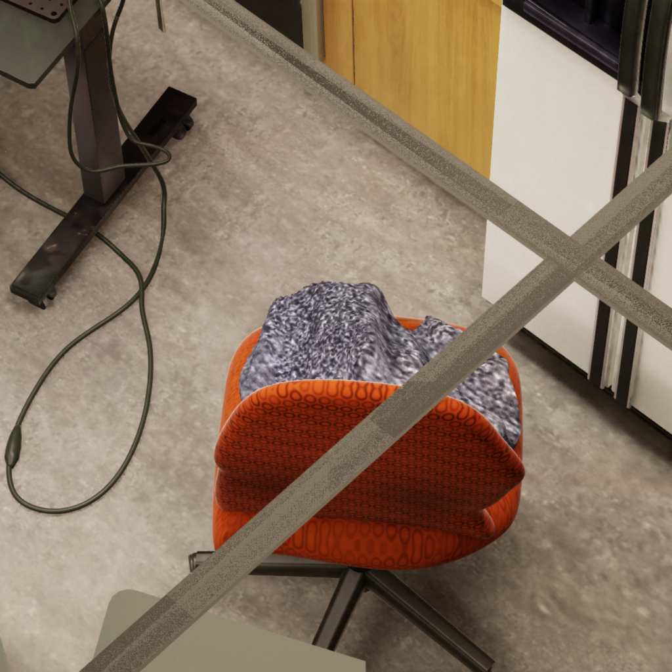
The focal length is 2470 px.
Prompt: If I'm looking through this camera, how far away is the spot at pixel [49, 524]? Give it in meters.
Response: ~4.74 metres

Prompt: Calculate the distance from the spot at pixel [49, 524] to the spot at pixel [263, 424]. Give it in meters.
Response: ~1.01 metres

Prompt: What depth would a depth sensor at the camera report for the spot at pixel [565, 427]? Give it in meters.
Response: ~4.86 metres

